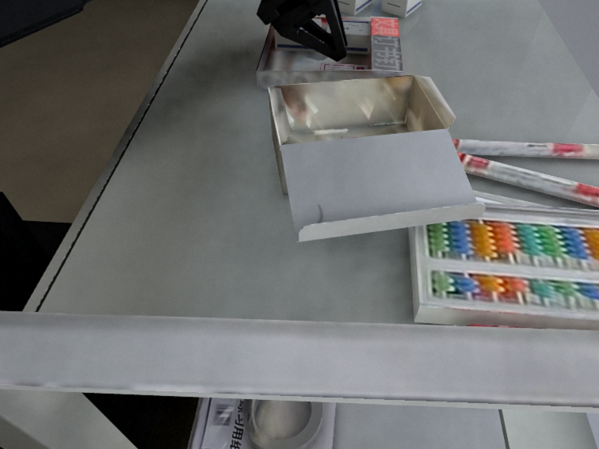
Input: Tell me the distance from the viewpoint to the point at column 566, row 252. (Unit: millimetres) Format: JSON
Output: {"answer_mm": 318}
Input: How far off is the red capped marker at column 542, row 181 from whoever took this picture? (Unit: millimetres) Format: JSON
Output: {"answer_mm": 377}
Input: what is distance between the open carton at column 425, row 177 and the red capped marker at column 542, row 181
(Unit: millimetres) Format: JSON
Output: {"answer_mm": 123}
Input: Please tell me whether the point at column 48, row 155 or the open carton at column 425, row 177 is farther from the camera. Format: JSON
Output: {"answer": "point at column 48, row 155"}
